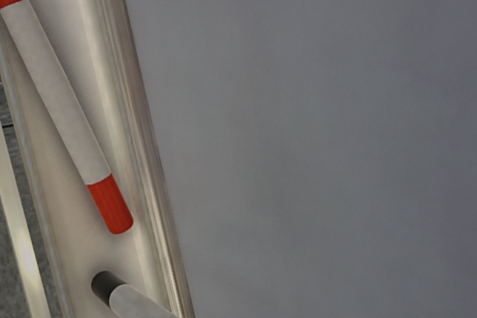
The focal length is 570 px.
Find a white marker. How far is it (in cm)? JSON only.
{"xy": [52, 99], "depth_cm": 20.5}
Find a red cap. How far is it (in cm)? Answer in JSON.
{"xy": [115, 208], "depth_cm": 21.8}
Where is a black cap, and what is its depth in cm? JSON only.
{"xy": [103, 289], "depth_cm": 21.1}
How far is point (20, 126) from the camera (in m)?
0.205
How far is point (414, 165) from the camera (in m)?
0.110
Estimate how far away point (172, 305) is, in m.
0.228
